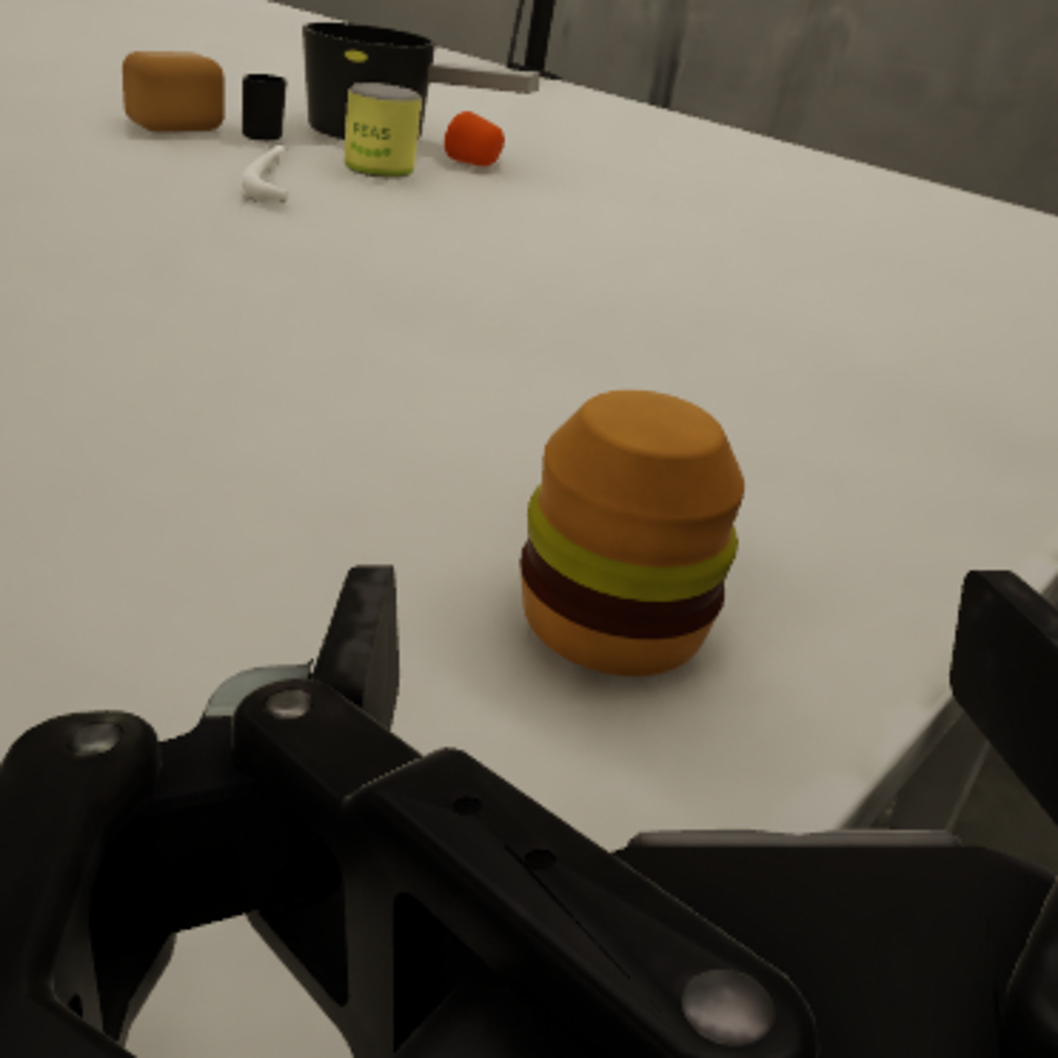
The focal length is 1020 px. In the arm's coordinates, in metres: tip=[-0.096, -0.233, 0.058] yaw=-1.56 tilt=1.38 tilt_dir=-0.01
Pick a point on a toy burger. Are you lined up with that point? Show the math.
Toy burger: at (654, 489)
Spot straight below the gripper: (596, 869)
Error right in the picture ≈ 0.010 m
Error up in the picture ≈ 0.059 m
Picture right, in the arm's axes = (cos(yaw), sin(yaw)) = (cos(-1.56), sin(-1.56)) = (0.011, -1.000)
Picture up, in the arm's axes = (-sin(yaw), cos(yaw)) = (1.000, 0.011)
Move = error right · picture right + error up · picture up = 0.010 · (0.011, -1.000) + 0.059 · (1.000, 0.011) = (0.059, -0.009) m
Target = tip + move = (-0.096, -0.233) + (0.059, -0.009) = (-0.037, -0.242) m
Length of the move = √(0.059² + (-0.009)²) = 0.060 m
Lined up (within 0.02 m)? 0.060 ≥ 0.02, so no
